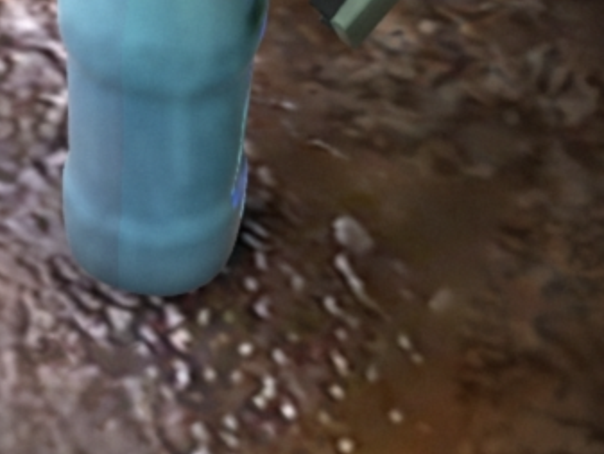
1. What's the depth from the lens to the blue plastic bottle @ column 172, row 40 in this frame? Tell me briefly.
Roughly 34.0 centimetres.
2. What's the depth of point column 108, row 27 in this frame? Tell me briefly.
Roughly 34.0 centimetres.
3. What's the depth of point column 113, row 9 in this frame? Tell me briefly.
Roughly 33.7 centimetres.
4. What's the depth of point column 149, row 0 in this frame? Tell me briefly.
Roughly 33.3 centimetres.
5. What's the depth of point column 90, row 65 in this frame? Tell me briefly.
Roughly 35.1 centimetres.
